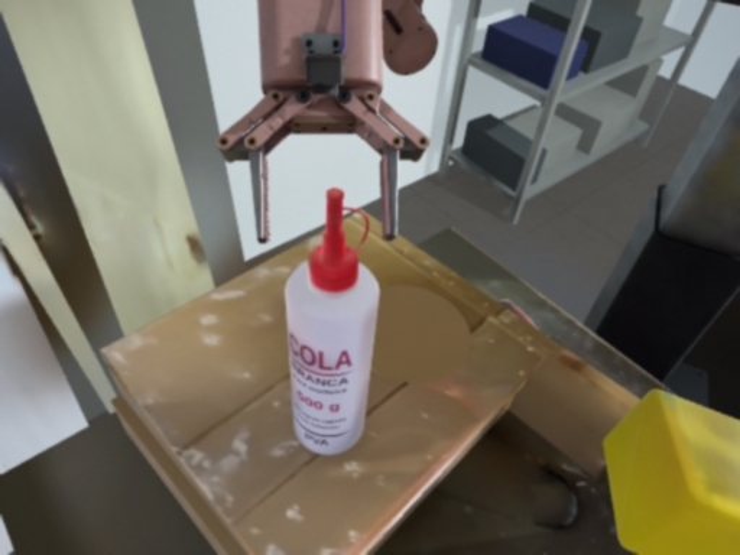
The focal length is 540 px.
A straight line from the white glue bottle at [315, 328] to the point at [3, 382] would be 990 millimeters long.
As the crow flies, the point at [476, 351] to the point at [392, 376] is 90 millimeters.
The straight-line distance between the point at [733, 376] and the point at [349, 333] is 1317 millimeters.
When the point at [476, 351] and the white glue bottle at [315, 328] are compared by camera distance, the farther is the point at [476, 351].
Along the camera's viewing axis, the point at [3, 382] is 1042 millimeters out.
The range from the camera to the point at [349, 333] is 338 millimeters.
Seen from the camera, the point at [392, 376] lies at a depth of 508 millimeters.
